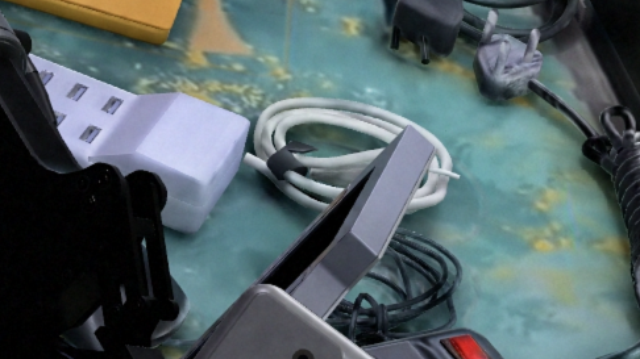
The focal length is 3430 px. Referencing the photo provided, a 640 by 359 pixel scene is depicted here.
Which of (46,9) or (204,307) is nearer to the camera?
(204,307)

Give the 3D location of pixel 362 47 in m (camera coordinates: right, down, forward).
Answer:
(0.020, -0.061, 1.574)

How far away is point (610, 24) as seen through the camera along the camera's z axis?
1.63m

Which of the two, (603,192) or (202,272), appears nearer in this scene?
(202,272)

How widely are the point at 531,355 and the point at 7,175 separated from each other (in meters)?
0.32

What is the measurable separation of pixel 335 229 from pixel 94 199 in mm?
83

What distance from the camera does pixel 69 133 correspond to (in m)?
1.43

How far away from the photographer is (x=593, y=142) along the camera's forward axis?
1.54 meters

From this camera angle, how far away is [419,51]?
158.2 cm

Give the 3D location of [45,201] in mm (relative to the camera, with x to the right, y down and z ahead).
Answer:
(-93, 8, 1157)

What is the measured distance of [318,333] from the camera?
0.78 metres

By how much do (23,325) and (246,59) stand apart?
0.41 metres

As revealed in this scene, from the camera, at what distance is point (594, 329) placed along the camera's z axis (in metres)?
1.43

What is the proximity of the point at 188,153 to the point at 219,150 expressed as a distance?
0.046 ft

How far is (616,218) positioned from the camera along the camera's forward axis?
1506mm

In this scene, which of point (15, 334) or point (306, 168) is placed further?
point (306, 168)

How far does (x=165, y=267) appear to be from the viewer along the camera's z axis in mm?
1147

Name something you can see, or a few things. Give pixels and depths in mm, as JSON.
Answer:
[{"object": "thin coiled cable", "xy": [373, 325], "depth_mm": 1389}, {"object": "white cable coil", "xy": [339, 174], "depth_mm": 1455}]
